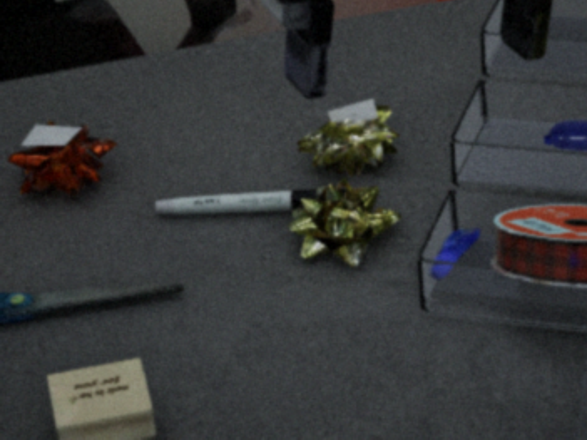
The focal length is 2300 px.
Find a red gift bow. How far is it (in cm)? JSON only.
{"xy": [56, 154], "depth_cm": 144.7}
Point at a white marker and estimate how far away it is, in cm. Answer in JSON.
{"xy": [245, 206], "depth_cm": 142.6}
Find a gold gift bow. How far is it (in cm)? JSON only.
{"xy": [353, 226], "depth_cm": 137.0}
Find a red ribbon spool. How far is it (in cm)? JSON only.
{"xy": [564, 230], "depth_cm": 127.4}
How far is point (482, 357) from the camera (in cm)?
128.2
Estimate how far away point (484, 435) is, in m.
1.22
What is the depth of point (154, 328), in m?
1.33
